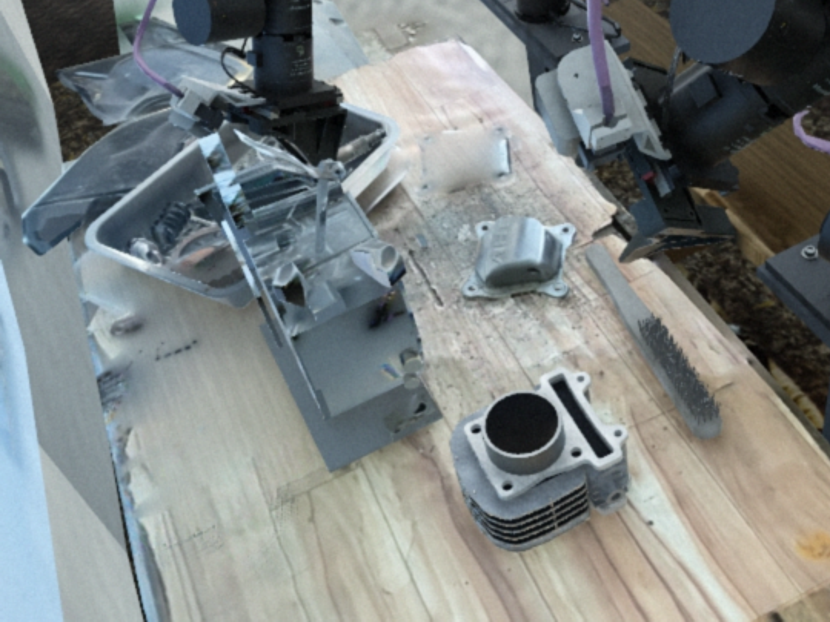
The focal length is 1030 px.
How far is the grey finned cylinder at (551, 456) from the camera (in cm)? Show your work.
Real size ≈ 12.8 cm
Endpoints: (464, 500), (618, 423)
Size in pixels = √((618 − 464)² + (500 − 423)²) = 172 px
Depth = focal length × real size ÷ size in pixels = 1030 × 12.8 ÷ 172 = 76.7 cm
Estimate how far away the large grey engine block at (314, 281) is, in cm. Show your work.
Real size ≈ 10.6 cm
Endpoints: (260, 308), (391, 245)
Size in pixels = √((391 − 260)² + (308 − 245)²) = 145 px
Depth = focal length × real size ÷ size in pixels = 1030 × 10.6 ÷ 145 = 75.3 cm
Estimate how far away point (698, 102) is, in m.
0.57
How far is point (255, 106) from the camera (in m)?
0.95
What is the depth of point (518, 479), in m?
0.74
